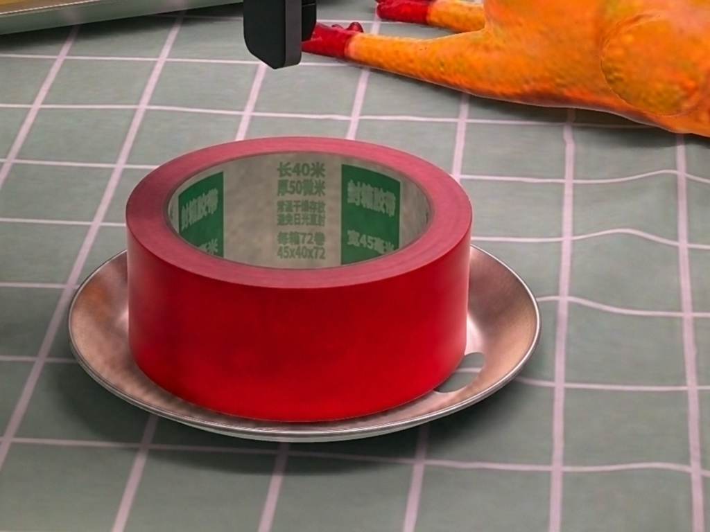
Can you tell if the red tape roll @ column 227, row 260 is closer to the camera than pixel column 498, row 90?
Yep.
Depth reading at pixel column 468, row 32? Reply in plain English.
Along the camera's viewing axis, pixel column 468, row 32 is 37.5 inches out.
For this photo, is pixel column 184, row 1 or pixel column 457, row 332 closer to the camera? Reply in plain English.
In the depth comparison of pixel column 184, row 1 and pixel column 457, row 332, the closer one is pixel column 457, row 332.
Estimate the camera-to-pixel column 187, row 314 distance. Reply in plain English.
Measured from the camera, pixel column 187, row 314 is 28.9 inches away.
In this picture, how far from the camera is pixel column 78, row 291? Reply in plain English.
Measured from the camera, pixel column 78, row 291 is 30.9 inches away.
